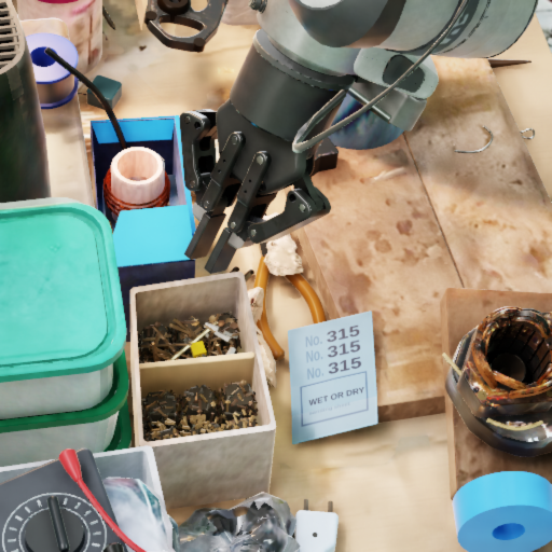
How much extra distance from the camera does the blue sandpaper sheet @ (319,357) have compared with the spot at pixel (295,47)? Around 0.19 meters.
How much extra distance from the camera does the spot at pixel (68,24) have compared with the spot at pixel (508,316)? Around 0.23 meters.
Do you think the spot at pixel (421,367) or the spot at pixel (32,278) is closer to the camera? The spot at pixel (32,278).
How far from the camera would you say the spot at pixel (229,455) is? Around 1.35 meters.
Estimate the distance from the camera to the spot at pixel (320,224). Around 1.53 meters.
What's the as-the-crow-flies distance from the blue sandpaper sheet @ (319,357) to the spot at pixel (320,224)? Around 0.13 meters.
